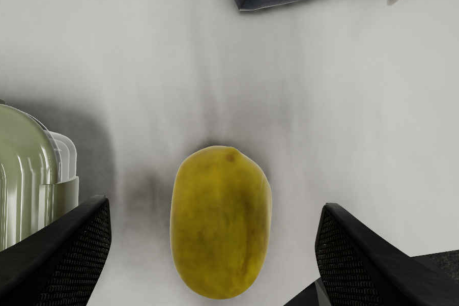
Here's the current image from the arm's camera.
Q1. How long is the yellow fruit? (in centimeters) Return JSON.
A1. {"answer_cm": 6.6}

Q2. Do you know how wide the yellow fruit is? (in centimeters) Return JSON.
A2. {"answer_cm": 4.4}

